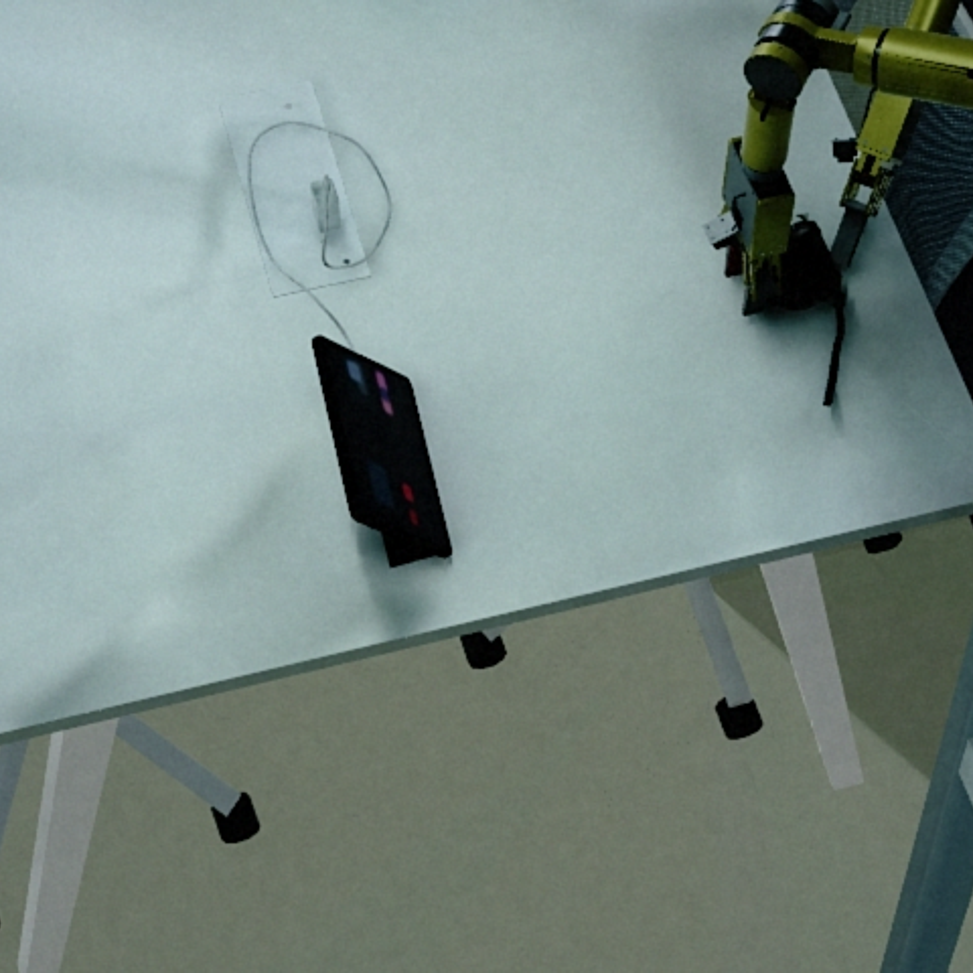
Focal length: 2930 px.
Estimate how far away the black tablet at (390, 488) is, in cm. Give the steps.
Real size ≈ 23.4 cm
Edges: (357, 352), (408, 563)
Apparent size = √((408 − 357)² + (563 − 352)²) = 217 px
Depth = focal length × real size / apparent size = 2930 × 23.4 / 217 = 316.0 cm
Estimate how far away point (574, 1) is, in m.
3.42
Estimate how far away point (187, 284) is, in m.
3.20
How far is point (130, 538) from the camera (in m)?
3.02
